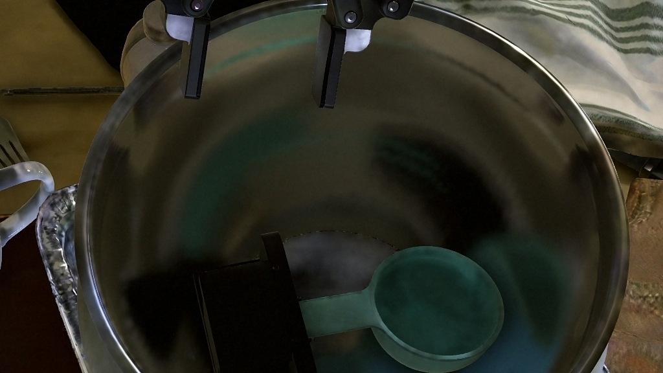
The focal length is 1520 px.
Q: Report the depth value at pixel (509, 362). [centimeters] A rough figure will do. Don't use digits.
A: seventy-nine centimetres
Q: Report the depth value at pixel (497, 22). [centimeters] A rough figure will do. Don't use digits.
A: one hundred twenty centimetres
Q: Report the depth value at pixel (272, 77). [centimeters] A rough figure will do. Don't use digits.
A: eighty centimetres
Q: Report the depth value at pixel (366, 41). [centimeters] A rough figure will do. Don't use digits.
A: sixty-six centimetres
